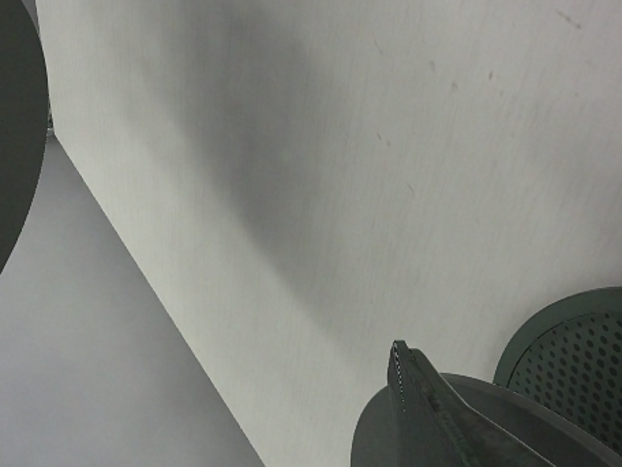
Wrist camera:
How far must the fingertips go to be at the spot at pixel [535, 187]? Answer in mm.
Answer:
146 mm.
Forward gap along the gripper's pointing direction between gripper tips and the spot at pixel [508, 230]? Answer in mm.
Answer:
106 mm.
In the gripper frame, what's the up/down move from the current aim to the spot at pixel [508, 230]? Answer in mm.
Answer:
Up: 17 mm.
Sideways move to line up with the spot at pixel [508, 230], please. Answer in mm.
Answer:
Right: 107 mm.
